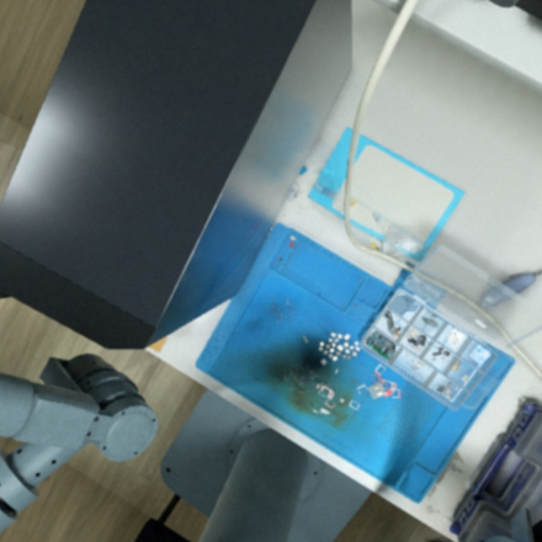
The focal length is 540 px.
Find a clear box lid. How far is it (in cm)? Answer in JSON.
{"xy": [436, 277], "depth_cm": 80.4}
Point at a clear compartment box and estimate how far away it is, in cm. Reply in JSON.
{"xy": [474, 367], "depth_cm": 83.6}
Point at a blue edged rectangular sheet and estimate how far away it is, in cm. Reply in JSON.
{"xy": [398, 189], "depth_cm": 86.5}
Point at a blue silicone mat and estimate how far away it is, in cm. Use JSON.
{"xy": [429, 429], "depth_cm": 89.9}
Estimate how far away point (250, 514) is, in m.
1.007
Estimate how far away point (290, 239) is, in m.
0.898
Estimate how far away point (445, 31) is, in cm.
35.2
